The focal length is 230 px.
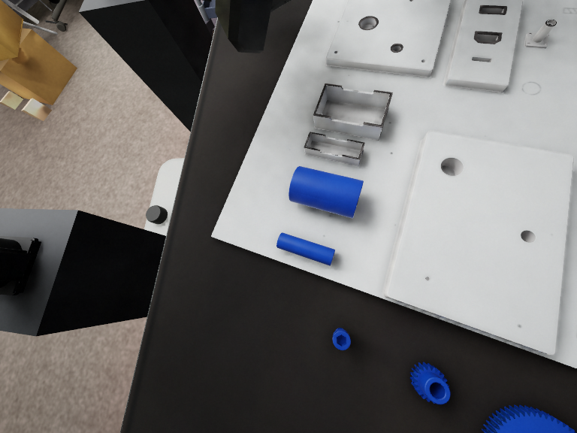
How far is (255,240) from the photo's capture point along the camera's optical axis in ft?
0.73

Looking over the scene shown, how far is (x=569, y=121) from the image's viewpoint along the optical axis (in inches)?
7.93

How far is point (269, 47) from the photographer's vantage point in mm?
298

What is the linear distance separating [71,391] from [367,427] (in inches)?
56.06

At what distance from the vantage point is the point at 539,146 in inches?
7.89

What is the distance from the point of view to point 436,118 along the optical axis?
0.736 ft

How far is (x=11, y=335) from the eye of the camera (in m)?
1.13

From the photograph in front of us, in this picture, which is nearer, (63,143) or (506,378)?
(506,378)

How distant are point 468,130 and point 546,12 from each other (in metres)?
0.16

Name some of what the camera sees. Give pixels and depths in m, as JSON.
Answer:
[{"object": "large blue cylinder", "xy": [330, 196], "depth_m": 0.189}, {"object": "thin blue cylinder", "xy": [300, 249], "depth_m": 0.198}, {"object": "blue hex socket cylinder", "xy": [338, 339], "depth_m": 0.171}, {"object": "small blue gear", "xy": [441, 393], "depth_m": 0.158}]

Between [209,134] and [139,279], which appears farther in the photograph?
[139,279]

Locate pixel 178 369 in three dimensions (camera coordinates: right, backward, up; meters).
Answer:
(-0.099, -0.209, -0.137)

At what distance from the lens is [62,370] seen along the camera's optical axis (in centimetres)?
103.5

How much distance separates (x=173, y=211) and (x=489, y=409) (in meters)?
0.32

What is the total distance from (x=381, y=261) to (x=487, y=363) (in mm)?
100

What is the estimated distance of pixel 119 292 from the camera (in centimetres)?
34.0

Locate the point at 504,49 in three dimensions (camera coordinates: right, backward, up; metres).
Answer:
(0.206, -0.222, 0.159)

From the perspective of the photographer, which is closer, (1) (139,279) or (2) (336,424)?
(2) (336,424)
